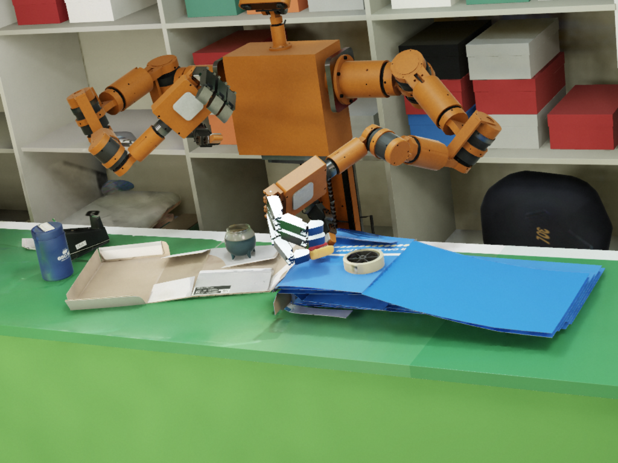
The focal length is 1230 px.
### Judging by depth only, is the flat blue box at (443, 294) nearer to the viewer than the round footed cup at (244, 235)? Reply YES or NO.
YES

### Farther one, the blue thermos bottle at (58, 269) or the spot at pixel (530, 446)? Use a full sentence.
When the blue thermos bottle at (58, 269) and the spot at pixel (530, 446) are compared by camera distance, the farther is the blue thermos bottle at (58, 269).

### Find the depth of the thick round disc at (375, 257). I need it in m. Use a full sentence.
The camera sees the thick round disc at (375, 257) at a depth of 2.76 metres.

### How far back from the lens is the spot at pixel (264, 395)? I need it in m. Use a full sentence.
The photo places the spot at pixel (264, 395) at a depth of 2.76 metres.

